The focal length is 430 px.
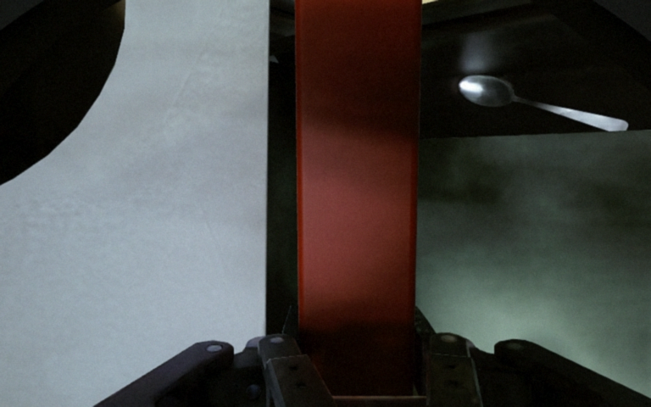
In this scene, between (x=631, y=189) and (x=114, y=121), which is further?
(x=631, y=189)

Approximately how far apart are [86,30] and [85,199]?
21.0cm

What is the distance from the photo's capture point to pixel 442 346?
131 mm

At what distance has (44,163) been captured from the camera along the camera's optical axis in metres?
0.190

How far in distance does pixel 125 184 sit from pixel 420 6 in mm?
161

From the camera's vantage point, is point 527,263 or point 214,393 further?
point 527,263

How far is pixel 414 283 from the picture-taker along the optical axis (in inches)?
5.71

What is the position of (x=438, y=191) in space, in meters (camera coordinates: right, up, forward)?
(0.107, 0.012, 0.409)

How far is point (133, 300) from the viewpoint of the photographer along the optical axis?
22.5cm

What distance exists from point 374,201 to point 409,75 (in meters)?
0.041

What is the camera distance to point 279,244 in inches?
19.00

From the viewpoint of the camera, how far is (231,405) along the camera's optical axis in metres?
0.128

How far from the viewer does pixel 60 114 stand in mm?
20

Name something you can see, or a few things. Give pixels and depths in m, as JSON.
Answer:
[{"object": "spoon", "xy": [492, 94], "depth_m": 0.461}]

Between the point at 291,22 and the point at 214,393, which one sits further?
the point at 291,22

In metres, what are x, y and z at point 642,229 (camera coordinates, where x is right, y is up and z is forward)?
(0.222, -0.018, 0.304)

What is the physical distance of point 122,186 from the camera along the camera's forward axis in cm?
21.5

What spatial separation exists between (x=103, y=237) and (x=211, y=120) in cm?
8.5
